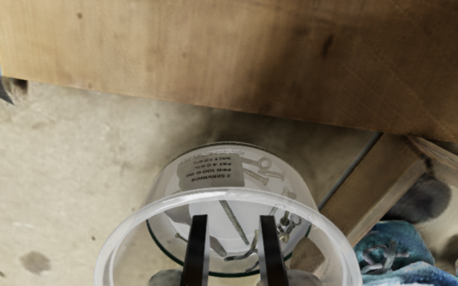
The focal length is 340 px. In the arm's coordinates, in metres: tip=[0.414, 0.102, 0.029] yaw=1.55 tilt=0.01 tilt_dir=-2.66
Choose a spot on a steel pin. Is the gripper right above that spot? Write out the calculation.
Steel pin: pixel (240, 231)
Going straight down, the gripper lands at: (233, 166)
Error right in the picture: about 0.005 m
Error up in the picture: about -0.045 m
Picture right, in the arm's axes = (cos(yaw), sin(yaw)) = (cos(1.55), sin(1.55)) = (0.021, 1.000)
Picture up, in the arm's axes = (-sin(yaw), cos(yaw)) = (-1.000, 0.021)
Move = error right * picture right + error up * picture up = 0.005 * (0.021, 1.000) + (-0.045) * (-1.000, 0.021) = (0.045, 0.004) m
New position = tip + move = (0.414, 0.102) + (0.045, 0.004) = (0.459, 0.106) m
Distance to move = sqrt(0.045^2 + 0.004^2) = 0.045 m
Lined up (within 0.02 m)? 0.045 >= 0.02, so no
